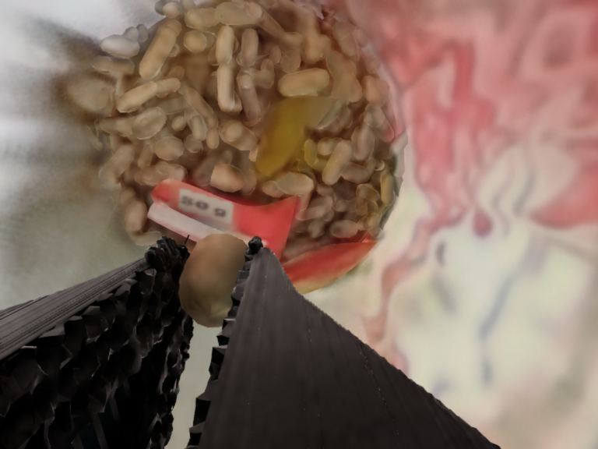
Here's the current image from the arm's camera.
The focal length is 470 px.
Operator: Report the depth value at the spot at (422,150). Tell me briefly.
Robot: Roughly 249 millimetres.
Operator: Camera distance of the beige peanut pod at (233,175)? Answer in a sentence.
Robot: The beige peanut pod at (233,175) sits about 254 millimetres away.
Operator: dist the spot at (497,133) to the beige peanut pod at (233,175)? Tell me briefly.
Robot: Straight line: 134 millimetres.
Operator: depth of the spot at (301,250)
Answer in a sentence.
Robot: The camera is 308 millimetres from the spot at (301,250).
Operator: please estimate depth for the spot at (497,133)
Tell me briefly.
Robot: Depth: 180 millimetres.
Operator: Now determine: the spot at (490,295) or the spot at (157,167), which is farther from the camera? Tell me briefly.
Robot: The spot at (157,167), I'd say.
